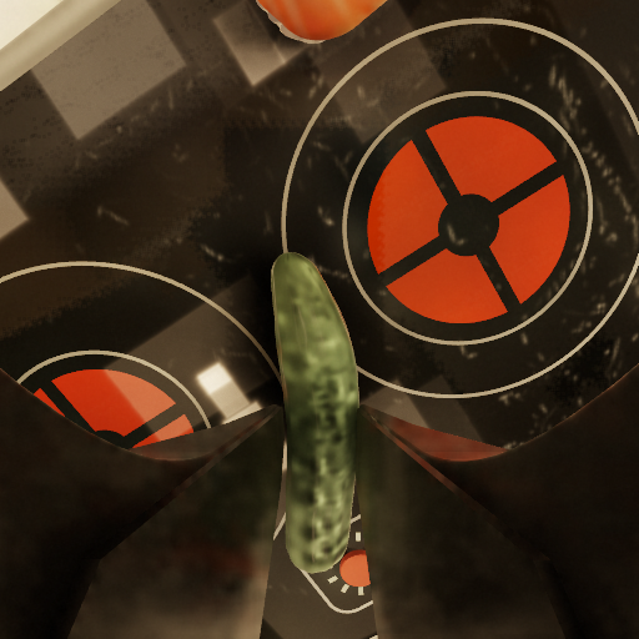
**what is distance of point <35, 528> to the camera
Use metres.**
Its depth is about 0.022 metres.

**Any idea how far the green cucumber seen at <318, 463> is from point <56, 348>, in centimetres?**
Around 7.4 centimetres, point to point.

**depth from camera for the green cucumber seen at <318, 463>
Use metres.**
The depth is 0.106 metres.

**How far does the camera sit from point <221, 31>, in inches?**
I'd estimate 4.1 inches.

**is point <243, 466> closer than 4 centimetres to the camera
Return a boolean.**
false

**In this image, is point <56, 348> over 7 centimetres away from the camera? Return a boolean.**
true

